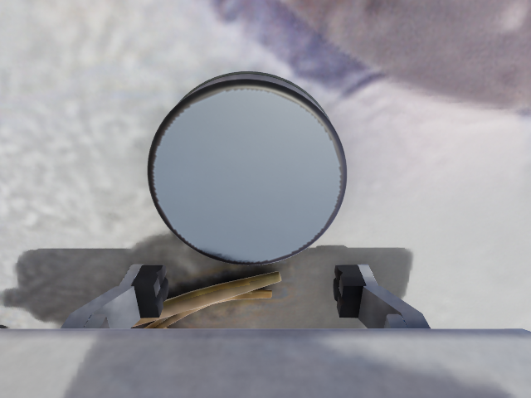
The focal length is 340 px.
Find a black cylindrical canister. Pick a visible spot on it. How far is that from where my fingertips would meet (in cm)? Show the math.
Where the fingertips would meet: at (250, 274), depth ~ 16.3 cm
Black cylindrical canister: at (231, 133), depth ~ 12.9 cm
Ahead = object depth - fingertip depth = 12.9 - 16.3 = -3.4 cm
Right of the fingertips ~ -0.6 cm
Down from the fingertips ~ -6.0 cm
Total distance = sqrt(ahead**2 + right**2 + down**2) = sqrt((-3.4)**2 + (-0.6)**2 + (-6.0)**2) = 6.9 cm
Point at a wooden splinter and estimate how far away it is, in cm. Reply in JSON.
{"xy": [177, 308], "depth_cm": 18.7}
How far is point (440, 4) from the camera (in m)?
0.132
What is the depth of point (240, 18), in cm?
13.4
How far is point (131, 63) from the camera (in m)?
0.141
